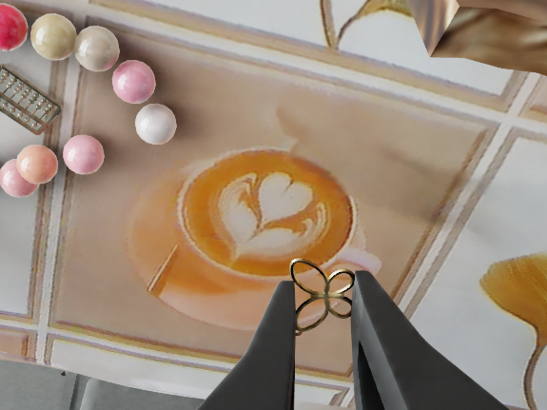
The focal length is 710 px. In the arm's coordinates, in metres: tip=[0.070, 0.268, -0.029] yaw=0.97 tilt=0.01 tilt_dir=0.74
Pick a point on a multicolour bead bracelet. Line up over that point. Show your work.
Multicolour bead bracelet: at (48, 40)
Spot straight below the gripper: (315, 189)
Error right in the image ≈ -0.056 m
Error up in the image ≈ 0.046 m
Image right, in the arm's axes = (cos(yaw), sin(yaw)) = (cos(0.97), sin(0.97)) = (0.565, 0.825)
Image up, in the arm's axes = (-sin(yaw), cos(yaw)) = (-0.825, 0.565)
Move = error right × image right + error up × image up = -0.056 × (0.565, 0.825) + 0.046 × (-0.825, 0.565) = (-0.070, -0.020) m
Goal = tip + move = (0.070, 0.268) + (-0.070, -0.020) = (0.000, 0.248) m
Length of the move = √((-0.070)² + (-0.020)²) = 0.073 m
Lined up before the move (within 0.02 m)? 0.073 ≥ 0.02, so no
